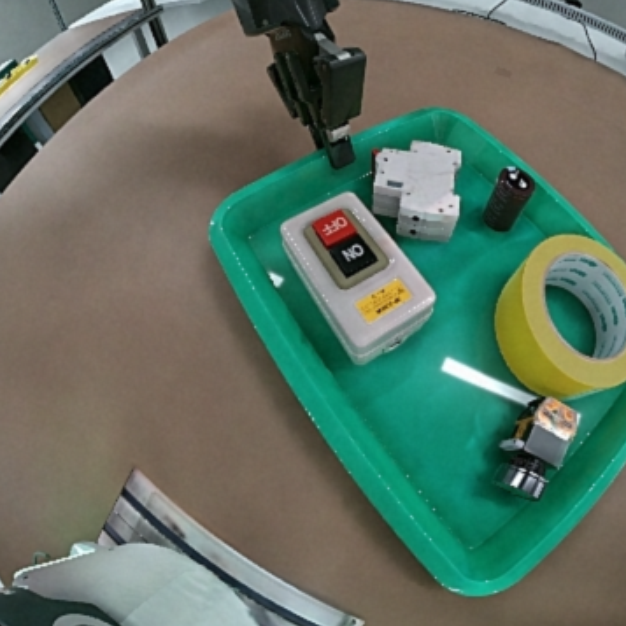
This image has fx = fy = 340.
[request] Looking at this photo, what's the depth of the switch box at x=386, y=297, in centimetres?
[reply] 19.0
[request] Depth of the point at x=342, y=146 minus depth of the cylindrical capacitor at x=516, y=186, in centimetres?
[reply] 4.6
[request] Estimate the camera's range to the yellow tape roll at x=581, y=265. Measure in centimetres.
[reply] 19.2
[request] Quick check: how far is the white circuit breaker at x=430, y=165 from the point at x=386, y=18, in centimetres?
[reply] 52.2
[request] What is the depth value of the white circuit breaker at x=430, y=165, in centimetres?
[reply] 24.2
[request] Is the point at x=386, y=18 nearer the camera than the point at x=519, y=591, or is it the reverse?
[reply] point at x=519, y=591
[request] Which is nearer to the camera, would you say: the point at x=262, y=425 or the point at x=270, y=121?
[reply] point at x=262, y=425
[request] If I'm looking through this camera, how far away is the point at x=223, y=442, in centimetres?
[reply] 22.7
